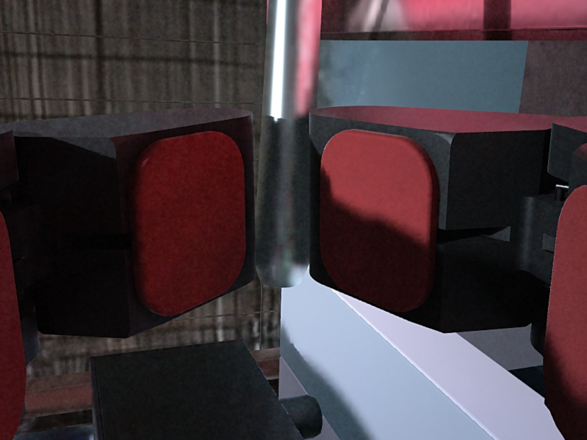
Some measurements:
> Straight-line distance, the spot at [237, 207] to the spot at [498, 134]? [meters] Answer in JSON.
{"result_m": 0.054}
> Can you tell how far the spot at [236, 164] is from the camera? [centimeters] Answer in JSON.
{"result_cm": 13.6}
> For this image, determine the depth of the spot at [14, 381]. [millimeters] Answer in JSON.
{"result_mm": 89}
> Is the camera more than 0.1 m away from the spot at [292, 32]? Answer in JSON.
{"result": true}
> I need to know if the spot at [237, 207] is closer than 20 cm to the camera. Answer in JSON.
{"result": true}
